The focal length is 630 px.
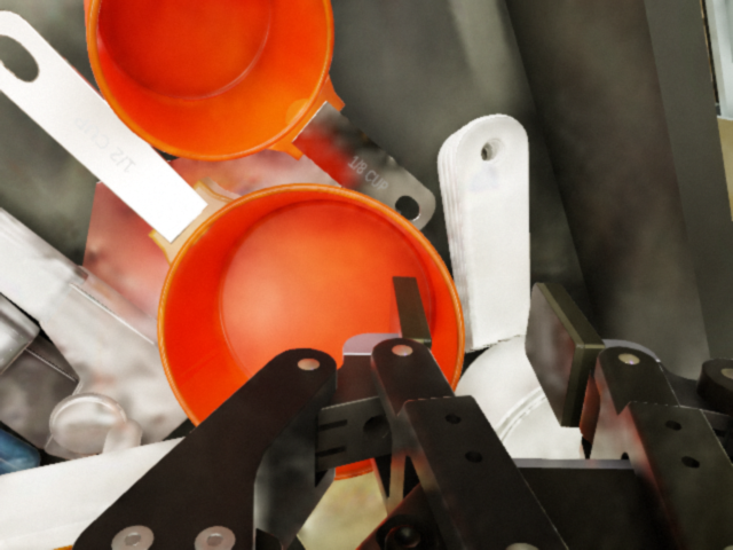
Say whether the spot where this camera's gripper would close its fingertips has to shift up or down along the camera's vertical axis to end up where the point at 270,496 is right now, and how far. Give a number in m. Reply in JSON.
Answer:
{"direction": "down", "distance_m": 0.025}

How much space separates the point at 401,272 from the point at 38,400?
117mm

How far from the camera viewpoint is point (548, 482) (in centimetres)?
9.4

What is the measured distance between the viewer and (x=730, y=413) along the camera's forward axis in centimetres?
11.7

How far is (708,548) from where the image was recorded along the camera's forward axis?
7.6cm

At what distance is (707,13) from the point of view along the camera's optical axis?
0.718 feet

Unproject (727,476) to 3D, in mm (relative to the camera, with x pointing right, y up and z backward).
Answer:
(50, -28, -88)

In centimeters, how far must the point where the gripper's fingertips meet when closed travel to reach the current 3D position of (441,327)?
1.0

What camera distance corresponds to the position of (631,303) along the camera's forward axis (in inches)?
8.36

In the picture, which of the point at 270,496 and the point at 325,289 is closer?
the point at 270,496

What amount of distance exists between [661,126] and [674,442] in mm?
87

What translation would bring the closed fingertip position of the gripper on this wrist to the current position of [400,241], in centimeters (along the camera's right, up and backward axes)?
(-1.9, 2.0, -1.0)

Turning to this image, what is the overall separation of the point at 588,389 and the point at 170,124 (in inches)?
4.66

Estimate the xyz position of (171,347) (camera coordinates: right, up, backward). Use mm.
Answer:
(-51, -19, -167)

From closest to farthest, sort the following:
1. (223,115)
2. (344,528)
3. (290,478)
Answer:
(290,478), (223,115), (344,528)

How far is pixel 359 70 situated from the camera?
0.627 feet

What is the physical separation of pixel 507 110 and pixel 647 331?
87 mm

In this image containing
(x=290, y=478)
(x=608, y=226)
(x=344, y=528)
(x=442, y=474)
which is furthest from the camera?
(x=344, y=528)

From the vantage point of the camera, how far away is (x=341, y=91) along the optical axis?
7.56 inches

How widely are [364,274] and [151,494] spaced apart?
10.8 centimetres

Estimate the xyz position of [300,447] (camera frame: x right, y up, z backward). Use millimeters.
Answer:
(-11, -29, -107)

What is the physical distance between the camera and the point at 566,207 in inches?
8.86

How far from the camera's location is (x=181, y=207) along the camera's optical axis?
0.15 meters

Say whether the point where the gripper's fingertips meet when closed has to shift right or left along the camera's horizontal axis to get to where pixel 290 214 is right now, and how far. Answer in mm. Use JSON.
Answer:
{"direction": "left", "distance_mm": 51}

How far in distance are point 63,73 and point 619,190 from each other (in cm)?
15.1

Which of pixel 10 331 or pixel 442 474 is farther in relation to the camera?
pixel 10 331

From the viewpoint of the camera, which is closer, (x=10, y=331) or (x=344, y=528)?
(x=10, y=331)
